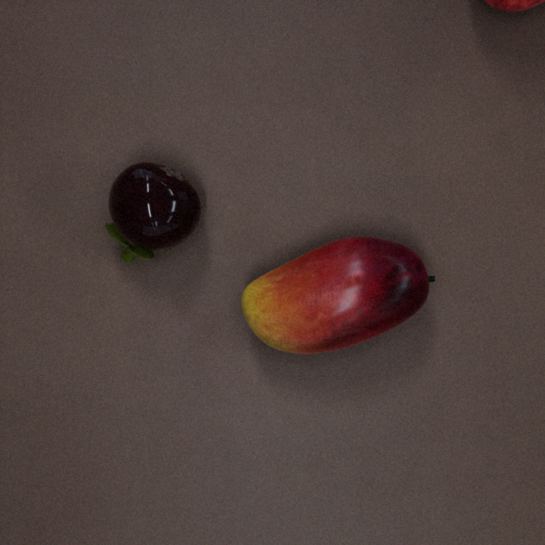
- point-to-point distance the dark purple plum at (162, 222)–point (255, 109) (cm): 12
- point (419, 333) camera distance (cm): 66
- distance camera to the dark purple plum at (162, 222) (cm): 63
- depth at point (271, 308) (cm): 63
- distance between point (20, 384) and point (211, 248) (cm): 16
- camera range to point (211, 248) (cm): 68
